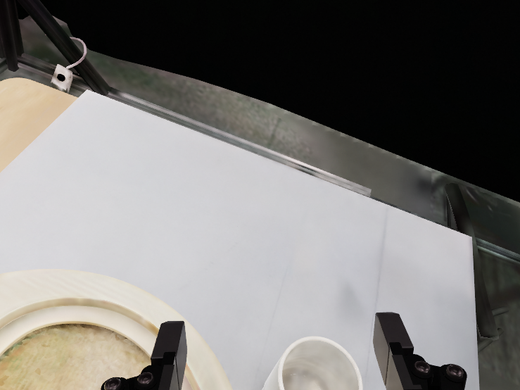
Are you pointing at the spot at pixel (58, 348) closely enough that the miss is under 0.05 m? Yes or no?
No.
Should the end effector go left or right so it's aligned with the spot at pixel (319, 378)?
right
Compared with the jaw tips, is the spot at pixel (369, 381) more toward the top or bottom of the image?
Bottom.
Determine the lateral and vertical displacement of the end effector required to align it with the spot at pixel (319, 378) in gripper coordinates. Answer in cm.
4.1 right and 18.8 down
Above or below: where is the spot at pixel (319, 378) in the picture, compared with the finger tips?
Below.
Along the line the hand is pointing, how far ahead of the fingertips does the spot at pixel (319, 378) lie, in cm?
15.1
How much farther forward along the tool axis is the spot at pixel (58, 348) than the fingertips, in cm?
4.5
